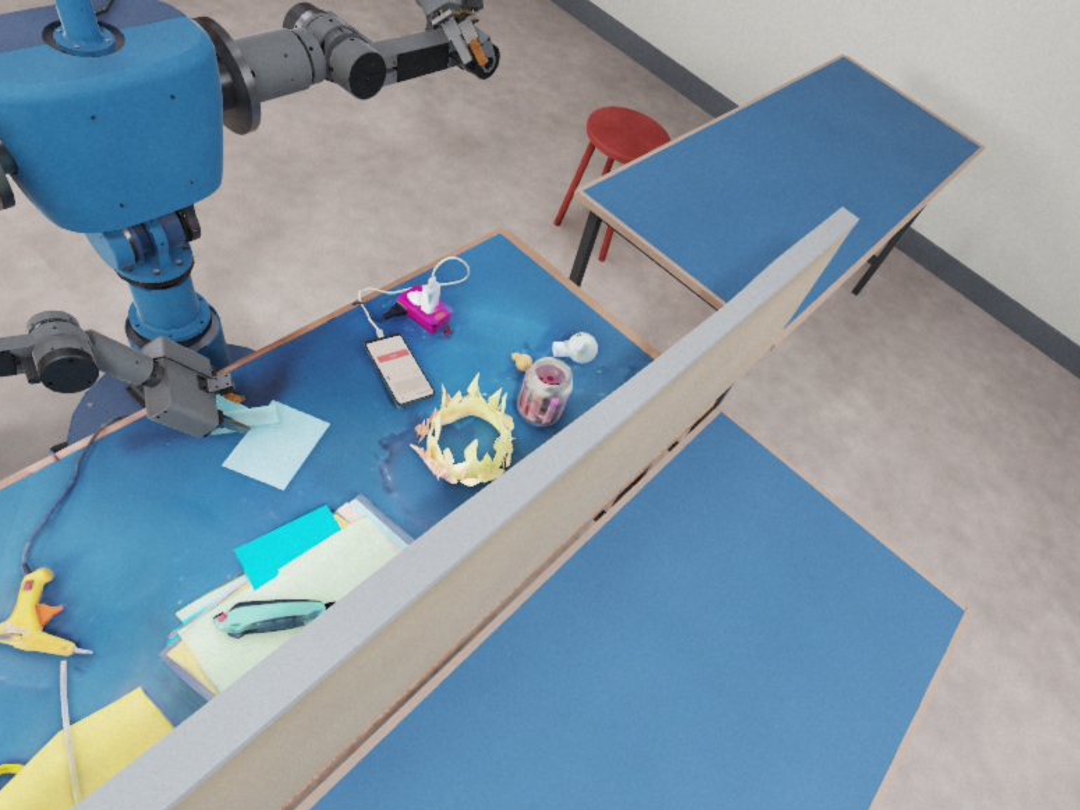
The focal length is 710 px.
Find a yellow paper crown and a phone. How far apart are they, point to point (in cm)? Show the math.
Yellow paper crown: at (450, 409), depth ≈ 127.3 cm
Phone: at (389, 365), depth ≈ 133.4 cm
Difference across the image ≈ 15.2 cm
Depth difference = 133.4 - 127.3 = 6.1 cm
Distance = sqrt(difference across the image^2 + depth difference^2) = sqrt(15.2^2 + 6.1^2) = 16.4 cm
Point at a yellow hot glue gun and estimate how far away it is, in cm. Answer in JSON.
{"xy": [32, 616], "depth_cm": 93.9}
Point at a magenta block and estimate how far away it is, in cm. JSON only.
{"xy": [445, 314], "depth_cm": 140.5}
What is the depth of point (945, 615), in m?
1.369
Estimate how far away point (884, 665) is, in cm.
127.1
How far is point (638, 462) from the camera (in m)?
1.277
